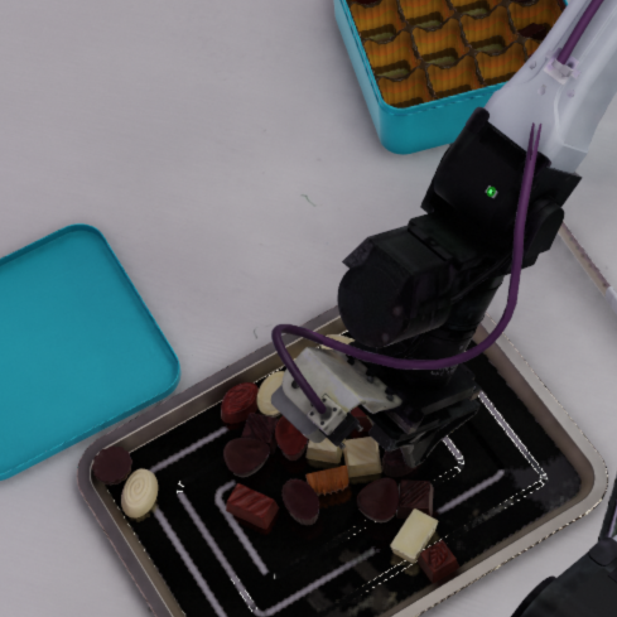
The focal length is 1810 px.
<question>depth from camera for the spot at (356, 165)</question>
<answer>1.55 metres</answer>
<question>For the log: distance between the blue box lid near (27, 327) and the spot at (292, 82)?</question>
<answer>0.33 metres</answer>
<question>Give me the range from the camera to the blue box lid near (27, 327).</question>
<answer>1.49 metres</answer>
